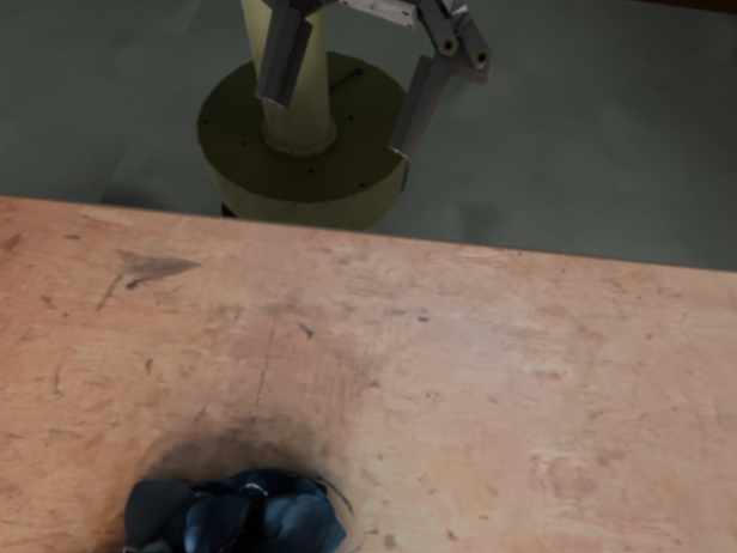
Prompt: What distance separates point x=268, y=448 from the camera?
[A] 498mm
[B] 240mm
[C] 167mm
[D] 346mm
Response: D

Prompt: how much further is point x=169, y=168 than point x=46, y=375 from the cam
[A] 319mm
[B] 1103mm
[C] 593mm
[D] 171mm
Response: B

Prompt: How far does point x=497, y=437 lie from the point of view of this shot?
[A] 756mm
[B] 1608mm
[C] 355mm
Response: C

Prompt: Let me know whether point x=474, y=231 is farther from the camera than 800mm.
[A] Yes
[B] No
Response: A

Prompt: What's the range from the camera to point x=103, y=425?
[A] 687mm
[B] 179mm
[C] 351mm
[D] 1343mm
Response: C

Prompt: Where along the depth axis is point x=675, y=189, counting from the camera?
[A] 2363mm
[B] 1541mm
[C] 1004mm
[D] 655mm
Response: B

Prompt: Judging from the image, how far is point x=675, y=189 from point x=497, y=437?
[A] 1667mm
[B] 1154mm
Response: A

